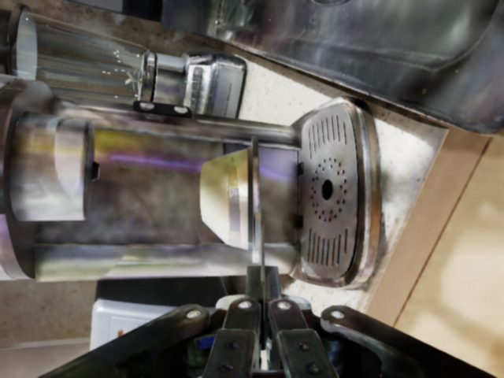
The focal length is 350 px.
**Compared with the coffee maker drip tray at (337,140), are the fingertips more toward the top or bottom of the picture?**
Bottom

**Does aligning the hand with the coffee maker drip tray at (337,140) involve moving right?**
Yep

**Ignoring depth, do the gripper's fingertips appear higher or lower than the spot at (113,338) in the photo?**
Higher

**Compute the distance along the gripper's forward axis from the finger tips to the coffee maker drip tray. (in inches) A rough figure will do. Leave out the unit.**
5

